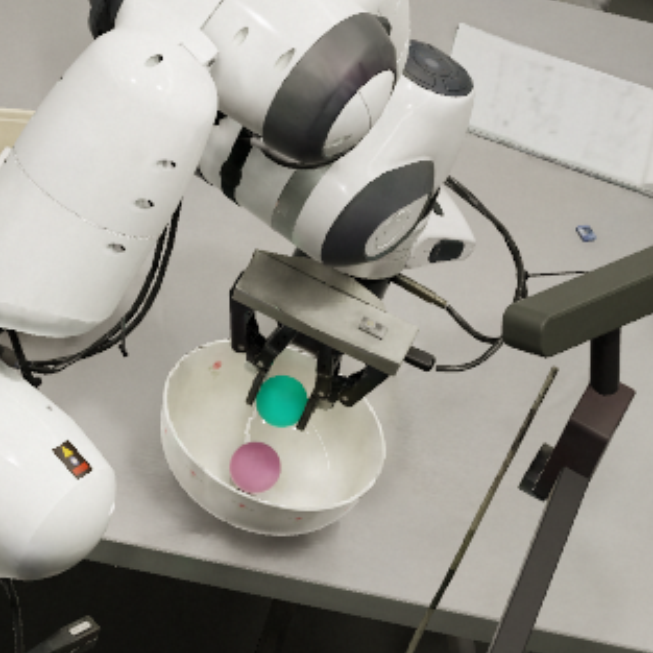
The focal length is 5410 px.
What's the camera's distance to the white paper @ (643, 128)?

I'd say 4.60 metres.

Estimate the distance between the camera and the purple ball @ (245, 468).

It's about 4.10 metres away.

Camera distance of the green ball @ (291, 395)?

Roughly 4.08 metres from the viewpoint.

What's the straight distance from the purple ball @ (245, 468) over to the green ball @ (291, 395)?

I get 0.07 metres.

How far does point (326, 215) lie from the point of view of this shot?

That's 3.82 metres.

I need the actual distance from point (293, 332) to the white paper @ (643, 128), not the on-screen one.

I'd say 0.66 metres.

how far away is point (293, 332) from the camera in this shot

Estimated at 4.04 metres.

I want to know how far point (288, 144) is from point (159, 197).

Around 0.09 metres, point to point.

